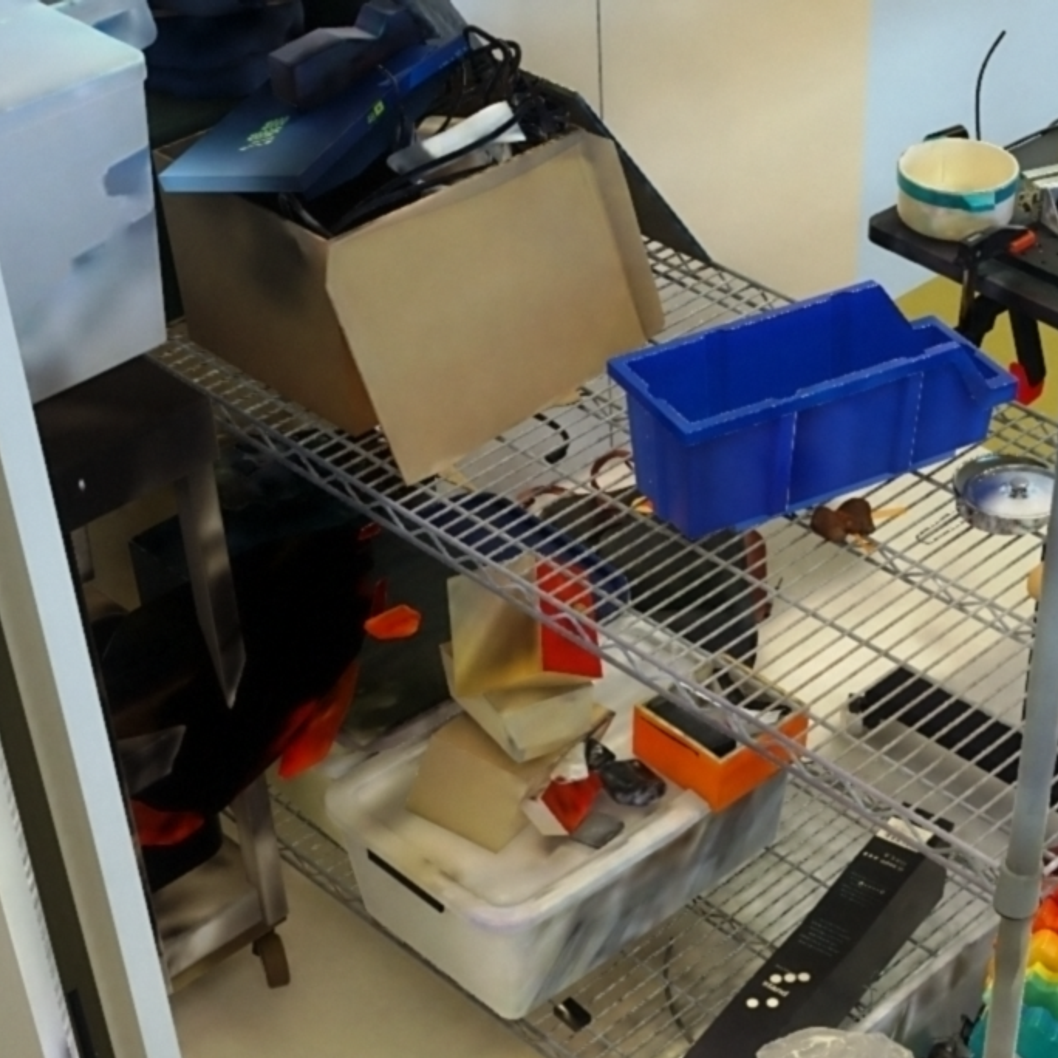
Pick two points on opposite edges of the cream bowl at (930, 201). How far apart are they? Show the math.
True span ≈ 12.4 cm
Edges: (897, 187), (1017, 187)
Span in the image = 1017 − 897 = 120 px
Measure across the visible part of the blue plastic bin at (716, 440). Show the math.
True span ≈ 17.7 cm
Edges: (788, 304), (846, 493)
Span in the image = √((846 − 788)² + (493 − 304)²) = 198 px
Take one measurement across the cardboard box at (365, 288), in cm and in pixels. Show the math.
True span ≈ 42.7 cm
Edges: (225, 360), (619, 160)
Span in the image = √((619 − 225)² + (360 − 160)²) = 442 px
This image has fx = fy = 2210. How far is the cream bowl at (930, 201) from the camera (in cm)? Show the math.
Distance = focal length × true span ÷ span in the image = 2210 × 12.4 ÷ 120 = 228.4 cm
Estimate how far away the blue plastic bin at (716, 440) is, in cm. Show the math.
Distance = focal length × true span ÷ span in the image = 2210 × 17.7 ÷ 198 = 197.6 cm
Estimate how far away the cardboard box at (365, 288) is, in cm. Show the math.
Distance = focal length × true span ÷ span in the image = 2210 × 42.7 ÷ 442 = 213.5 cm
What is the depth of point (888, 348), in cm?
207.0
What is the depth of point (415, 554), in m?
2.58
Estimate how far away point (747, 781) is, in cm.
233.4
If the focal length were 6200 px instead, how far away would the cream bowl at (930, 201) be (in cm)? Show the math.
Distance = focal length × true span ÷ span in the image = 6200 × 12.4 ÷ 120 = 640.7 cm
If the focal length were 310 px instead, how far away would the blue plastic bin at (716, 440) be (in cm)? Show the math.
Distance = focal length × true span ÷ span in the image = 310 × 17.7 ÷ 198 = 27.7 cm
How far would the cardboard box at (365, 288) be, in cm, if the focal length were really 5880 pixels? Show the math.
Distance = focal length × true span ÷ span in the image = 5880 × 42.7 ÷ 442 = 568.0 cm
